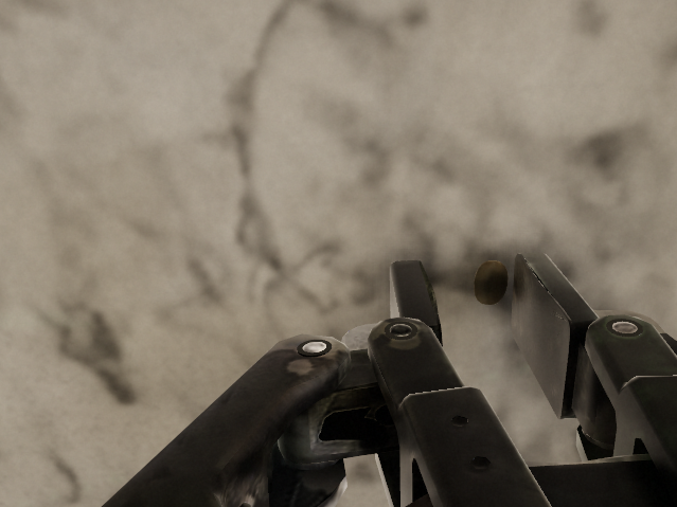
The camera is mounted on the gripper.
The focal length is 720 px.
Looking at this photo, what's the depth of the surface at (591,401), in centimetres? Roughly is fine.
13cm

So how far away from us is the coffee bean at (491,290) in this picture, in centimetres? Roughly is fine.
17cm

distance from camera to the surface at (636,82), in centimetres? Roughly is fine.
16cm

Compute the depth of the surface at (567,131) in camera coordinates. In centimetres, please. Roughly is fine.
16cm

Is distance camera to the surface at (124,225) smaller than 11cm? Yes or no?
No

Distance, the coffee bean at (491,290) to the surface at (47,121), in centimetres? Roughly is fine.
11cm

